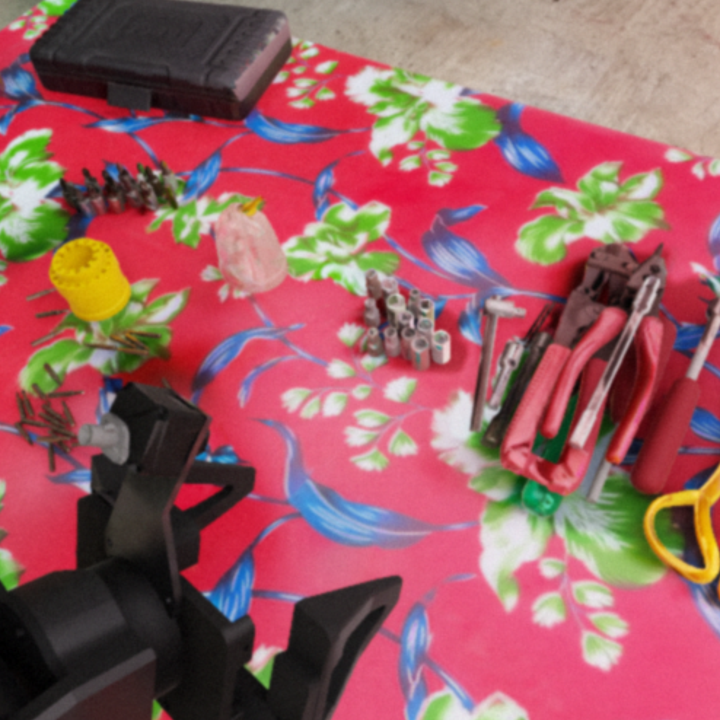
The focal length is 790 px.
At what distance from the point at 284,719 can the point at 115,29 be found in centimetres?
70.7

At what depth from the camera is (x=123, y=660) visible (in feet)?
0.86

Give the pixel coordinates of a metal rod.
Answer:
[507,366]

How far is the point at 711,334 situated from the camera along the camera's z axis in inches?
20.41

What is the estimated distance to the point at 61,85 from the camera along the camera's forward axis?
0.80 meters

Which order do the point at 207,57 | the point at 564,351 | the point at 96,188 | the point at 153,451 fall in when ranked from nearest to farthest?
the point at 153,451, the point at 564,351, the point at 96,188, the point at 207,57

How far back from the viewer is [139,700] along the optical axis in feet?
0.90

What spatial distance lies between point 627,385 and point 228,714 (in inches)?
12.70

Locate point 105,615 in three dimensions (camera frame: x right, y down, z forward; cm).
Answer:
(-8.9, 8.9, 27.5)

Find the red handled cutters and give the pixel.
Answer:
(601, 333)

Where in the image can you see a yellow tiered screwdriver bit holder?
(91, 267)

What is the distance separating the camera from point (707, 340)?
0.52 meters

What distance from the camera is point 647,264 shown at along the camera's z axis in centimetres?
54.9

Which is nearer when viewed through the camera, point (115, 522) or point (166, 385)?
point (115, 522)

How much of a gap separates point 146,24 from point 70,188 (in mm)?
219

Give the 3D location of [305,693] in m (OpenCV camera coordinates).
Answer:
(-0.020, 0.121, 0.289)

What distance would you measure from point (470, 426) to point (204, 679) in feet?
0.91

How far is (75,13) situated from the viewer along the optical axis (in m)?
0.81

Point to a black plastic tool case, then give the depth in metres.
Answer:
(197, 59), 0.736 metres

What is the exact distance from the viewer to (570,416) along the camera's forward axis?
0.50 meters

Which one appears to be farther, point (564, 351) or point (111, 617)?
point (564, 351)
